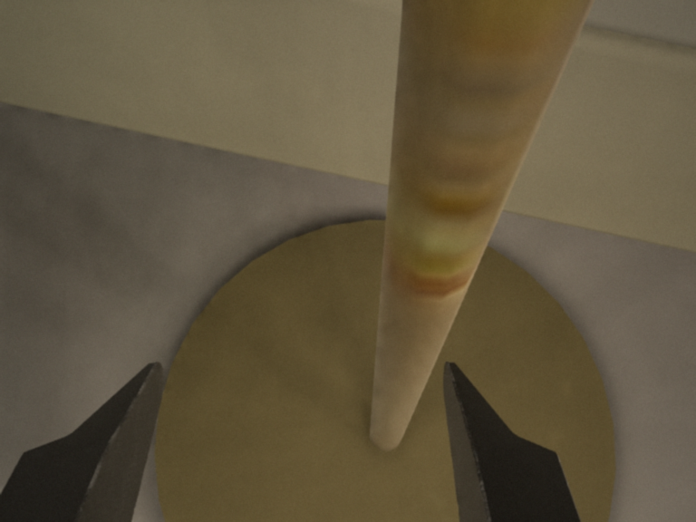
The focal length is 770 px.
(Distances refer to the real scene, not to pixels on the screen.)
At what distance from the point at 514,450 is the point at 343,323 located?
0.367 meters

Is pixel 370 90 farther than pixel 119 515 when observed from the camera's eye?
Yes

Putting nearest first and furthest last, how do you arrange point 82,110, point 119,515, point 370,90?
point 119,515
point 370,90
point 82,110

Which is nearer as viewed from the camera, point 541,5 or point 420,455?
point 541,5

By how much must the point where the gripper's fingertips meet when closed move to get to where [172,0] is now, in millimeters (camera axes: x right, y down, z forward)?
(-57, -118, 136)

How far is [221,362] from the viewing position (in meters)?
0.475

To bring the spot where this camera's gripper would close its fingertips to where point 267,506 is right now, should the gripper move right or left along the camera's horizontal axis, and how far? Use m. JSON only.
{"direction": "left", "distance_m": 0.038}

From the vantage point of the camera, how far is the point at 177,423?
0.466 meters

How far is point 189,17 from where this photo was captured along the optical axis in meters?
0.295

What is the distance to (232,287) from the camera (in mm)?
490

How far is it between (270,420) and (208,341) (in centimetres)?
6.3

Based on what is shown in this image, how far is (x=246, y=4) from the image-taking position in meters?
0.278

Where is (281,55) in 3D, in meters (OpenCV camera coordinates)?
(-0.027, -0.082, 0.307)

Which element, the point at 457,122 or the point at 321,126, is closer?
the point at 457,122

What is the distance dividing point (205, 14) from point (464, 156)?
0.726 feet

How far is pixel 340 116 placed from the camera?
0.347 meters

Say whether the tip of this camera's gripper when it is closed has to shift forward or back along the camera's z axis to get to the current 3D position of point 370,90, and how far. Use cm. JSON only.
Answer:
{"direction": "forward", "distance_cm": 16.8}

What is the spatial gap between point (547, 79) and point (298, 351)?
40.3cm

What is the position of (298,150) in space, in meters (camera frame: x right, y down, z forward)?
(-0.025, -0.057, 0.396)

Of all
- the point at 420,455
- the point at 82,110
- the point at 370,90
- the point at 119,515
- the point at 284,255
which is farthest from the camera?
the point at 284,255

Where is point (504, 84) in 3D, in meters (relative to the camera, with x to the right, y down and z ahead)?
(0.016, -0.018, 0.080)

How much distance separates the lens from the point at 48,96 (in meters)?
0.401

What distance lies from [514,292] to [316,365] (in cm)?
13.5

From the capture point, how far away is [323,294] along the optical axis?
487 mm

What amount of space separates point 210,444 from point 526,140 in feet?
1.314

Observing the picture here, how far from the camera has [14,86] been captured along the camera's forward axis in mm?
398

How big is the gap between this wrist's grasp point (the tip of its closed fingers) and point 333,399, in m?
0.321
